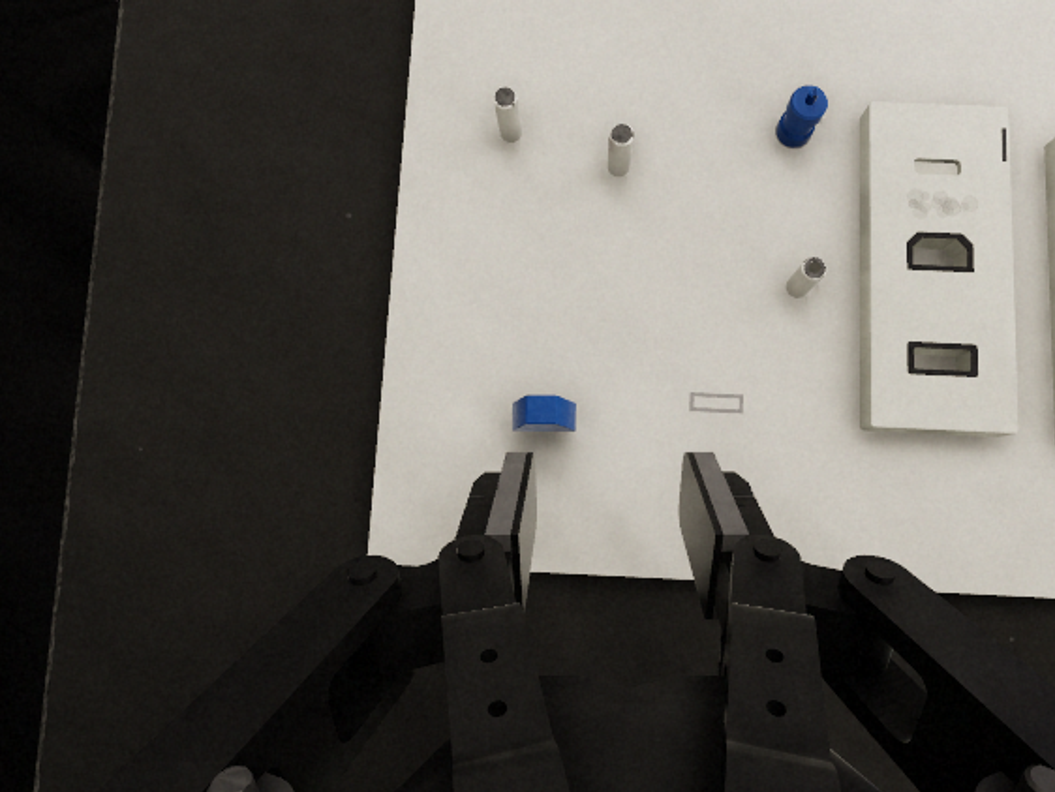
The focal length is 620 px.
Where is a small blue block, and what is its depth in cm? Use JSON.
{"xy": [560, 410], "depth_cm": 18.7}
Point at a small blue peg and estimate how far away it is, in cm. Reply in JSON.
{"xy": [796, 126], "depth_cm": 20.9}
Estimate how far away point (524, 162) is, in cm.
22.0
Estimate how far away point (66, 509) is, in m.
0.213
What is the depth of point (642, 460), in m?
0.208
